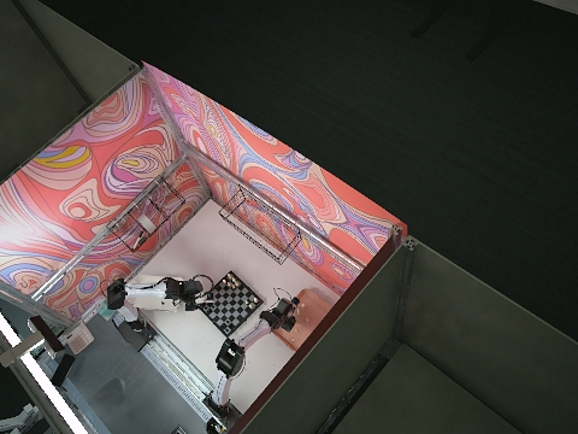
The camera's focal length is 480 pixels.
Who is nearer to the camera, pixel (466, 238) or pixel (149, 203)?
Pixel (149, 203).

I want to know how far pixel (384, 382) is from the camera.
2.09 m.

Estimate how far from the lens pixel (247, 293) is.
2.36 m.

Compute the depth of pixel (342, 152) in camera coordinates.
3.65 m.

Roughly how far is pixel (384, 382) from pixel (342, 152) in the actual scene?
1.96 m.

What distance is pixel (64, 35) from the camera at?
2.42 m.

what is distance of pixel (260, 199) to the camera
2.11 m.

